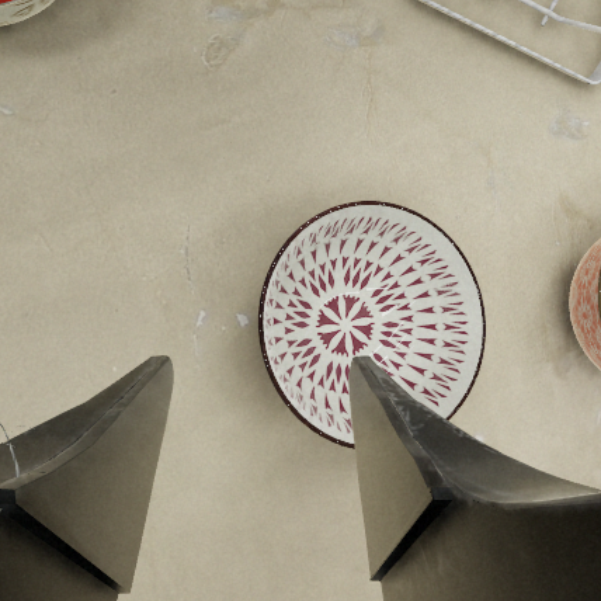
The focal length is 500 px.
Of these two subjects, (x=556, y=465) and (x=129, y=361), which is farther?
(x=556, y=465)

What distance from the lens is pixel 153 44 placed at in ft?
0.892

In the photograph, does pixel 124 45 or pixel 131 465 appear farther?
pixel 124 45

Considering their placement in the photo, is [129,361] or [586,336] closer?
[129,361]

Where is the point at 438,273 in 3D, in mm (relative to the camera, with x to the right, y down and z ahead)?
(73, -15, 264)

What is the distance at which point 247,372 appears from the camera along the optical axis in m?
0.275

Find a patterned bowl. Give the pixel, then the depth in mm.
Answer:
[14,11], 213 mm

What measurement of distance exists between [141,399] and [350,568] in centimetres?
21.9

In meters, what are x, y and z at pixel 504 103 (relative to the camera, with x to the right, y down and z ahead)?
(0.140, -0.135, 0.338)

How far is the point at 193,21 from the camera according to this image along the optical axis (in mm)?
279

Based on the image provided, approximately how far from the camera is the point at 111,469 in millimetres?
98

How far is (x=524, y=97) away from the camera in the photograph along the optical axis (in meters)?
0.343

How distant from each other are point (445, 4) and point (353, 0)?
68mm

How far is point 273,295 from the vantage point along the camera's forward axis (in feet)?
0.800

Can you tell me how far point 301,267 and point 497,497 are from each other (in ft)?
0.661

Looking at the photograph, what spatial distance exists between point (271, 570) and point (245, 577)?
0.014 metres

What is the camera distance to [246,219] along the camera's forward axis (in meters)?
0.280

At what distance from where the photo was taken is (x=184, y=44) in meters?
0.277
